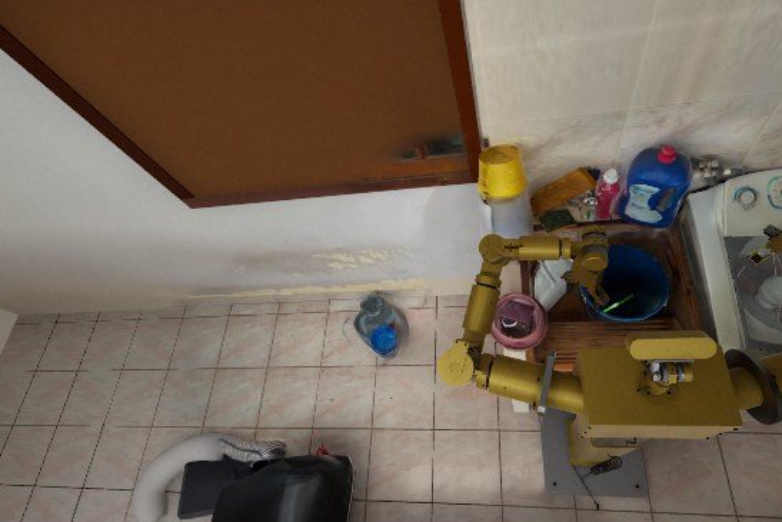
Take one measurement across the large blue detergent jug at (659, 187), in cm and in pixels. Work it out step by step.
Physical size ≈ 19.2 cm
Edges: (626, 177), (683, 195)
Size in pixels = sqrt((683 - 626)^2 + (195 - 177)^2) = 60 px
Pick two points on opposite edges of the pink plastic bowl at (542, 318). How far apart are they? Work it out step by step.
Physical size ≈ 19.6 cm
Edges: (513, 351), (527, 294)
Size in pixels = sqrt((527 - 513)^2 + (351 - 294)^2) = 59 px
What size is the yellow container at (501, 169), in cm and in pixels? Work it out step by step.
Physical size ≈ 17.7 cm
Edges: (496, 146), (504, 197)
Size in pixels = sqrt((504 - 496)^2 + (197 - 146)^2) = 52 px
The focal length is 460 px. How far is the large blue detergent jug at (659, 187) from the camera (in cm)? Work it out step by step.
Distance = focal length * physical size / size in pixels = 460 * 19.2 / 60 = 147.2 cm
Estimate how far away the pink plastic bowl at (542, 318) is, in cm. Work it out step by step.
Distance = focal length * physical size / size in pixels = 460 * 19.6 / 59 = 152.8 cm
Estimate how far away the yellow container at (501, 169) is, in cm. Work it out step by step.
Distance = focal length * physical size / size in pixels = 460 * 17.7 / 52 = 156.6 cm
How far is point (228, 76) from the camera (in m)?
1.311
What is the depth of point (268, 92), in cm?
135.8
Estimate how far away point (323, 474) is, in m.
2.040
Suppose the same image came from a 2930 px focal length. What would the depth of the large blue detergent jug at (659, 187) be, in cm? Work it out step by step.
Distance = focal length * physical size / size in pixels = 2930 * 19.2 / 60 = 937.6 cm
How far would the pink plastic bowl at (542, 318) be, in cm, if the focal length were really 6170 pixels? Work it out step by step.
Distance = focal length * physical size / size in pixels = 6170 * 19.6 / 59 = 2049.7 cm
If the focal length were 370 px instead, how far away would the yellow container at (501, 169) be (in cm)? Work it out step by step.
Distance = focal length * physical size / size in pixels = 370 * 17.7 / 52 = 125.9 cm
